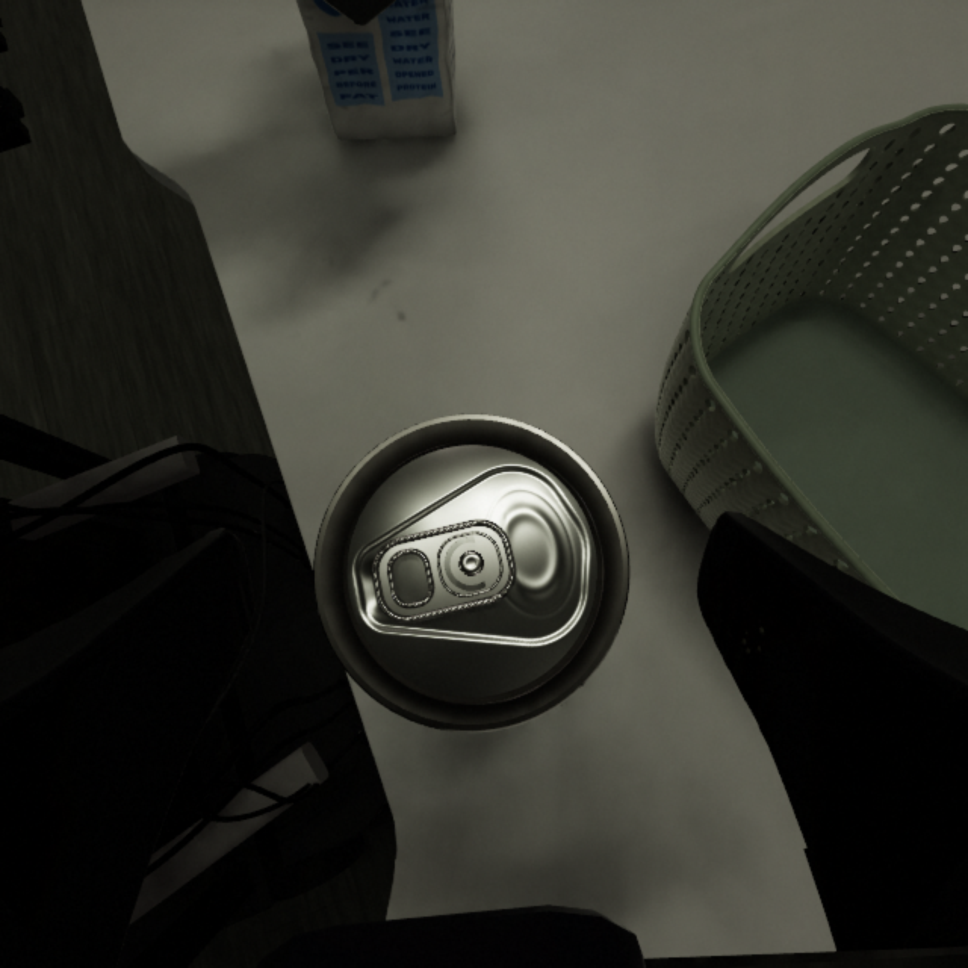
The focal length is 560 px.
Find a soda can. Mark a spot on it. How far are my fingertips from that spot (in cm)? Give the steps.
Where the fingertips would meet: pixel (472, 556), depth ~ 12.0 cm
Soda can: pixel (456, 519), depth ~ 9.9 cm
Ahead = object depth - fingertip depth = 9.9 - 12.0 = -2.1 cm
Right of the fingertips ~ -0.3 cm
Down from the fingertips ~ -0.9 cm
Straight-line distance = sqrt(ahead**2 + right**2 + down**2) = sqrt((-2.1)**2 + (-0.3)**2 + (-0.9)**2) = 2.3 cm
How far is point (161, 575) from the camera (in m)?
0.095
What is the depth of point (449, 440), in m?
0.105
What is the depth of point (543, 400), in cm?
25.8
